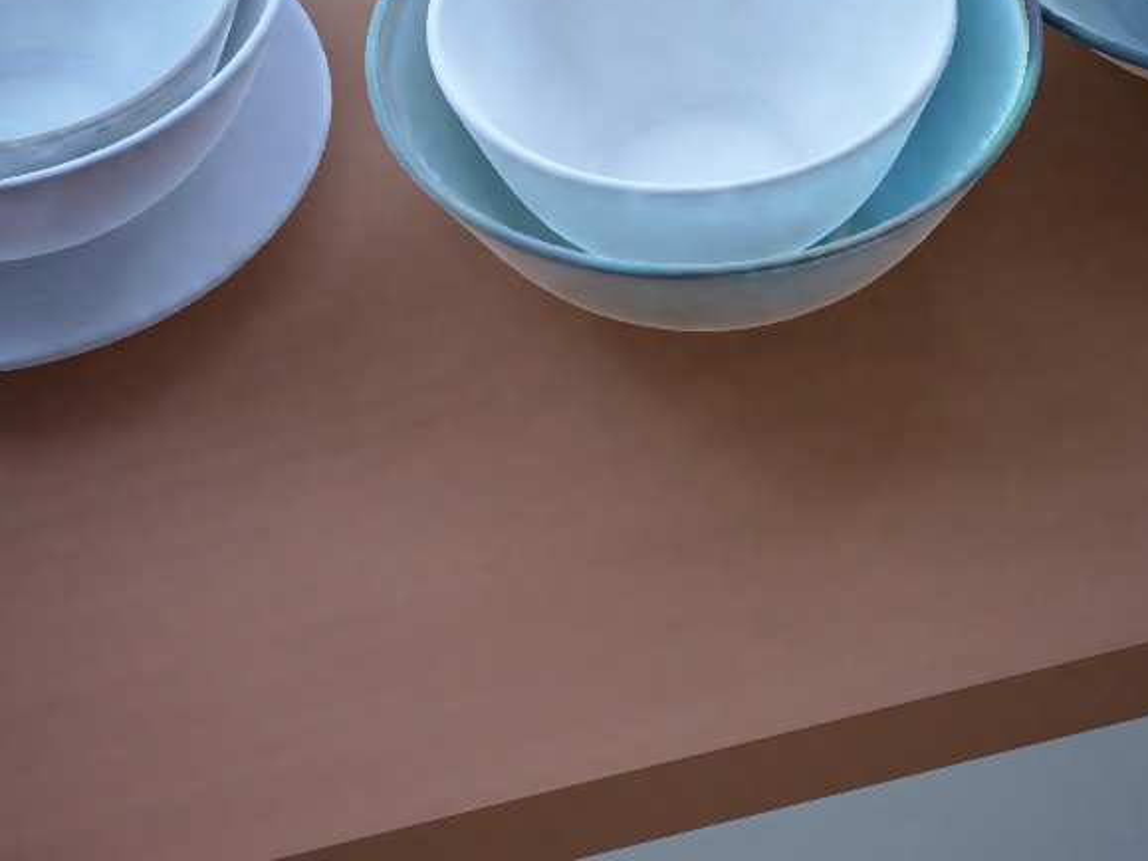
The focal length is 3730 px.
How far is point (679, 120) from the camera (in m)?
0.880
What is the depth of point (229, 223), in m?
0.860
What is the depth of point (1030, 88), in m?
0.809
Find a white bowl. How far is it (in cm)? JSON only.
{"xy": [698, 110], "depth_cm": 88.2}
